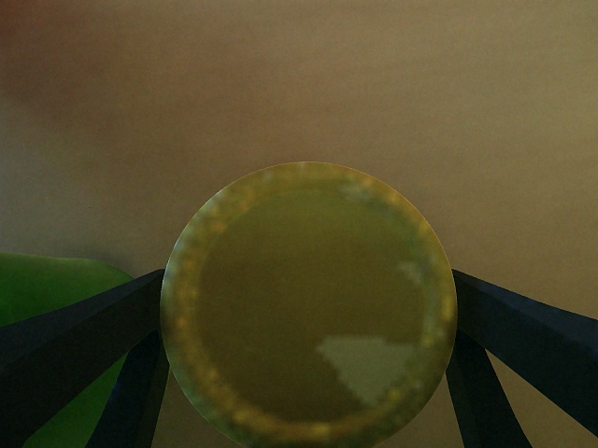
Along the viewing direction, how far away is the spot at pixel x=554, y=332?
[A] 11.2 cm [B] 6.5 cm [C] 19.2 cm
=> B
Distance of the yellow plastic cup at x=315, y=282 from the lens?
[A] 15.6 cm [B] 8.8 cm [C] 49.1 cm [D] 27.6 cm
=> B
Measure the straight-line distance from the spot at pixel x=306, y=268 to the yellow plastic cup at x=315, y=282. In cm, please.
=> 0.3 cm
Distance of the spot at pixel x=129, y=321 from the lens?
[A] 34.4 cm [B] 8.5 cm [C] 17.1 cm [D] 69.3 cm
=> B
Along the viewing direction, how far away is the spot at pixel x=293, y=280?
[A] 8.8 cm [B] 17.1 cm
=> A
